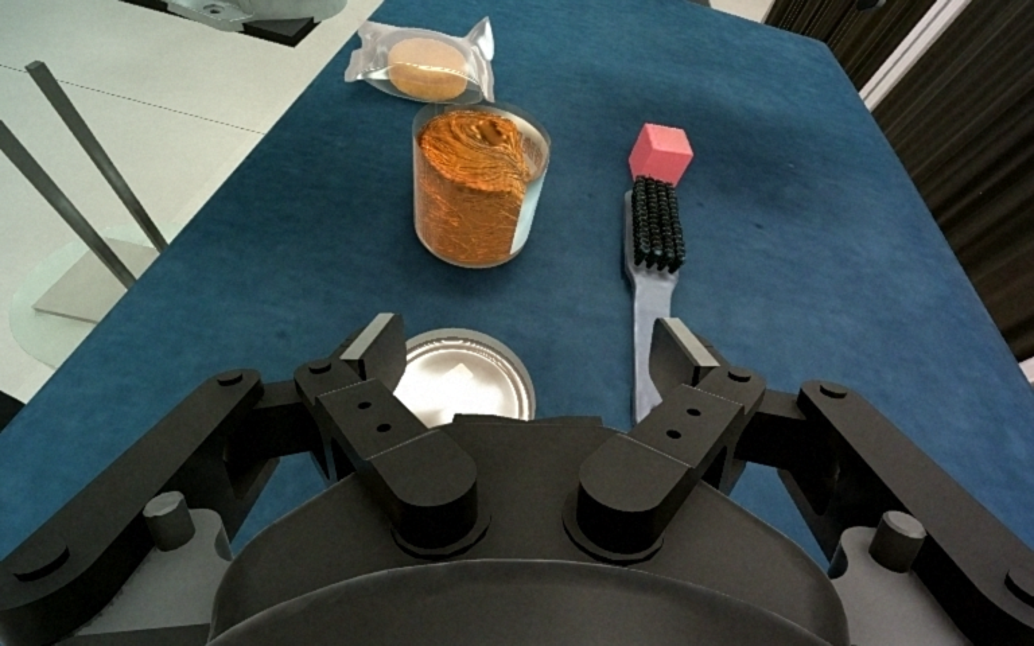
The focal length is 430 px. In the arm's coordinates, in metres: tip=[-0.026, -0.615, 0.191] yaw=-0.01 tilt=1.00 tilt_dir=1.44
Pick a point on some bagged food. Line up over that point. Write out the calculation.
Bagged food: pixel (423, 58)
Going straight down, the gripper lands at: (493, 425)
Gap right in the image ≈ -0.082 m
Gap up in the image ≈ 0.308 m
Image right, in the arm's axes = (cos(yaw), sin(yaw)) = (cos(-0.01), sin(-0.01)) = (1.000, -0.010)
Image up, in the arm's axes = (-sin(yaw), cos(yaw)) = (0.010, 1.000)
Move = gap right × image right + gap up × image up = -0.082 × (1.000, -0.010) + 0.308 × (0.010, 1.000) = (-0.079, 0.309) m
Target = tip + move = (-0.026, -0.615) + (-0.079, 0.309) = (-0.105, -0.306) m
Distance to move = √((-0.079)² + 0.309²) = 0.319 m
Lined up already (within 0.02 m)? 0.319 ≥ 0.02, so no
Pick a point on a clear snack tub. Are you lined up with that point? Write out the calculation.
Clear snack tub: pixel (478, 185)
Going straight down, the gripper lands at: (493, 425)
Gap right in the image ≈ -0.023 m
Gap up in the image ≈ 0.104 m
Image right, in the arm's axes = (cos(yaw), sin(yaw)) = (cos(-0.01), sin(-0.01)) = (1.000, -0.010)
Image up, in the arm's axes = (-sin(yaw), cos(yaw)) = (0.010, 1.000)
Move = gap right × image right + gap up × image up = -0.023 × (1.000, -0.010) + 0.104 × (0.010, 1.000) = (-0.022, 0.104) m
Target = tip + move = (-0.026, -0.615) + (-0.022, 0.104) = (-0.048, -0.511) m
Distance to move = √((-0.022)² + 0.104²) = 0.106 m
Lined up (within 0.02 m)? 0.106 ≥ 0.02, so no
